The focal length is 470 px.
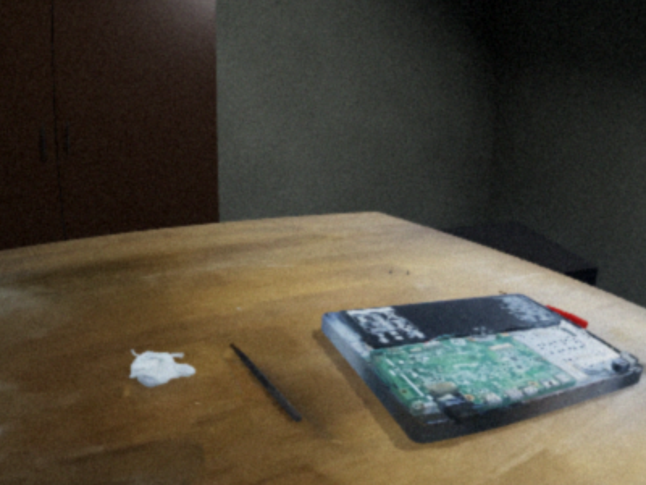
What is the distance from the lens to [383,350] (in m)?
0.42

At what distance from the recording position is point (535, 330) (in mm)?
495

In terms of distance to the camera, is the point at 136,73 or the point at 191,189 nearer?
the point at 136,73

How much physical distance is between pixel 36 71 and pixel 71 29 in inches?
8.82

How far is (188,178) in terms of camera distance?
78.88 inches

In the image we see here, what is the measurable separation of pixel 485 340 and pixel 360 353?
0.461 feet

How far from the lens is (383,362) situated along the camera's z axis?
393mm

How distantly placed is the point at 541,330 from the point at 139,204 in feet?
5.82

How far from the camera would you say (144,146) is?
187.3cm

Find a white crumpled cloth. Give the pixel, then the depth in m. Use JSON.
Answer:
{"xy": [159, 364], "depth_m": 0.389}

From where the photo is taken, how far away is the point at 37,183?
5.472ft

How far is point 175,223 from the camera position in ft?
6.62

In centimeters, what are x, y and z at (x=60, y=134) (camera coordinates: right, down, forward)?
(-103.5, -47.2, 167.9)

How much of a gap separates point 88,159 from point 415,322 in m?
1.71

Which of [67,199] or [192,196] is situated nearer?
[67,199]

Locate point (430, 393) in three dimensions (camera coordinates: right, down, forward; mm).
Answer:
(86, 114, 347)

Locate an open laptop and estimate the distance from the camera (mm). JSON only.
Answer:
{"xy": [507, 395], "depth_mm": 347}

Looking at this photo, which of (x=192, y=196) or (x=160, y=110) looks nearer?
(x=160, y=110)

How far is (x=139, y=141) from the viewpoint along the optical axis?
185.8 centimetres

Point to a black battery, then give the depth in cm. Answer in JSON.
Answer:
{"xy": [383, 335], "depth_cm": 44.8}
